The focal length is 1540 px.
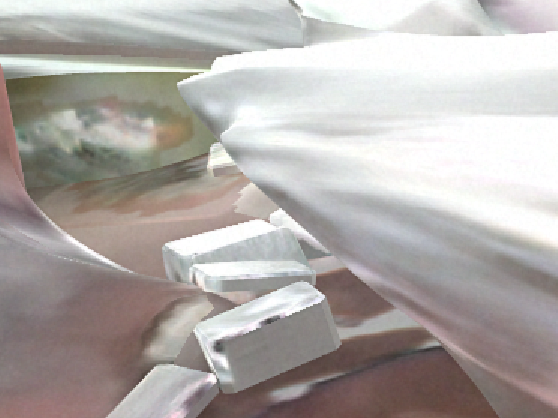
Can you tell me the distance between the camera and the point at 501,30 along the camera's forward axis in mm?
373

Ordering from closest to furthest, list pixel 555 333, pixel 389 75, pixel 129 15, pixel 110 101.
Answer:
pixel 555 333, pixel 389 75, pixel 129 15, pixel 110 101

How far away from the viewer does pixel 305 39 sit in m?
0.329

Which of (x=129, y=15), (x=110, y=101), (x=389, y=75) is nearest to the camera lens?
(x=389, y=75)

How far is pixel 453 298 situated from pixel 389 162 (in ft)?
0.075

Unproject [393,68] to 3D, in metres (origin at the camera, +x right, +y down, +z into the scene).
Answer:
(0.020, -0.025, 0.269)

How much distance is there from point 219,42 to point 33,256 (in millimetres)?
124

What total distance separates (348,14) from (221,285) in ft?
0.236

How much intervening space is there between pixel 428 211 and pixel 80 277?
14.0cm

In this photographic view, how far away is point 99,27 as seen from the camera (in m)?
0.450

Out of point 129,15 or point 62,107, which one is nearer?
point 129,15

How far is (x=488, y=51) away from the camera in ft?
0.905

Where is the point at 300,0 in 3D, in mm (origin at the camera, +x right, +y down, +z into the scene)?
(5, -47, 348)

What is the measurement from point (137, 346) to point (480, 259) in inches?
4.62

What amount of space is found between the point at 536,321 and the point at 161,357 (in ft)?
0.373

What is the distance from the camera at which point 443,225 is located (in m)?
0.229

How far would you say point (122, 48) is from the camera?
45.2 cm

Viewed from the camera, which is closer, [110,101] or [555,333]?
[555,333]

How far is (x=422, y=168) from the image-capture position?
0.233 m

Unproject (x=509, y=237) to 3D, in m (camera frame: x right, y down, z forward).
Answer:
(0.034, 0.004, 0.226)

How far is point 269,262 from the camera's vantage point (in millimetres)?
351

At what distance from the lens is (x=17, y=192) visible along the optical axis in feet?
1.212
